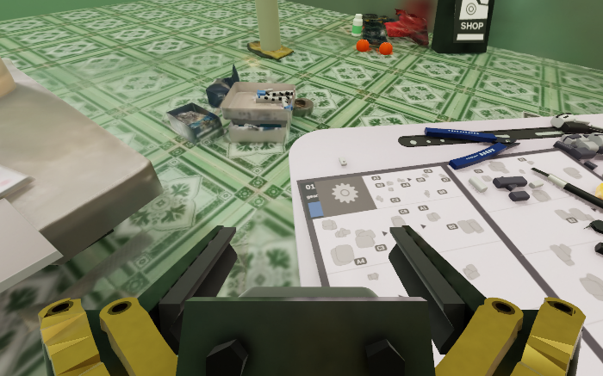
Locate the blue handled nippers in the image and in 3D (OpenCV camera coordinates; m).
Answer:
(459,163), at (0.195, -0.034, 0.313)

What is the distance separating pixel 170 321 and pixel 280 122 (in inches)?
29.50

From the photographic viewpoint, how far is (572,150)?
1.095 feet

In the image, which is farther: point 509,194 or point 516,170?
point 516,170

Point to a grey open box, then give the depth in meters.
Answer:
[240, 99], 0.834 meters

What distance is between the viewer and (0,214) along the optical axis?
314 mm

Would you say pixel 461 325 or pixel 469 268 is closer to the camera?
pixel 461 325

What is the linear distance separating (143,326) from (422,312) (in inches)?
3.22

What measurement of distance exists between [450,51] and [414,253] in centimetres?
159.7

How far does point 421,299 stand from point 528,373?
5.9 cm

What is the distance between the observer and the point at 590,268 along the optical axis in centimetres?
23.5

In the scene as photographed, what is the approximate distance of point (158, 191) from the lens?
1.407 feet

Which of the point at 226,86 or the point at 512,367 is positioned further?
the point at 226,86

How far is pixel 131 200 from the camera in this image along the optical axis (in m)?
0.396

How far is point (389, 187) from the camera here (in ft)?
0.983

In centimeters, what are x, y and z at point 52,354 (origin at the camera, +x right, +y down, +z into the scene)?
(-6.3, 4.1, 7.7)

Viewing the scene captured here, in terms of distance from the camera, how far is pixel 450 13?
1173 millimetres

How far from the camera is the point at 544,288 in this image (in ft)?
0.736

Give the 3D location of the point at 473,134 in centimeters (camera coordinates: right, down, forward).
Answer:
(24.2, -7.9, 35.2)
